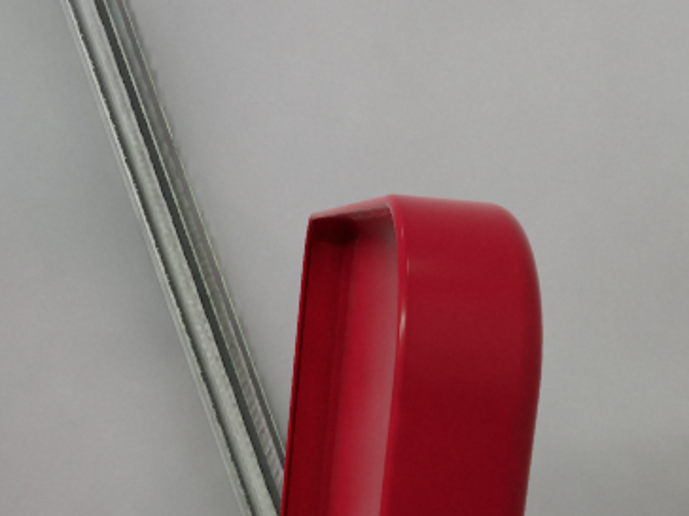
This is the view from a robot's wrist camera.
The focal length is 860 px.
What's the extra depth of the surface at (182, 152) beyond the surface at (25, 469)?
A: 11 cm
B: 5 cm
A

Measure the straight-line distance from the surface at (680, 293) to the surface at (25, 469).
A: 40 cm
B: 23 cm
A

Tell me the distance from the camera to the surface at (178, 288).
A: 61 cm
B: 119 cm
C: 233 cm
A

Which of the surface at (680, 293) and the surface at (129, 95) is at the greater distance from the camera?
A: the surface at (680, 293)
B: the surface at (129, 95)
B

